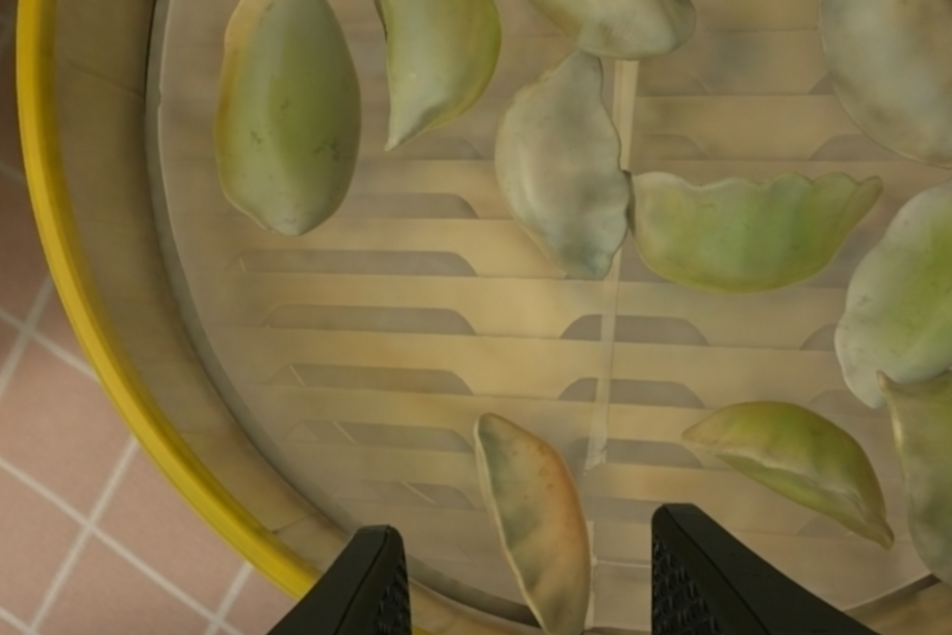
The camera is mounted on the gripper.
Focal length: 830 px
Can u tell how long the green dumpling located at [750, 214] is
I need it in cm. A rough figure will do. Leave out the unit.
4

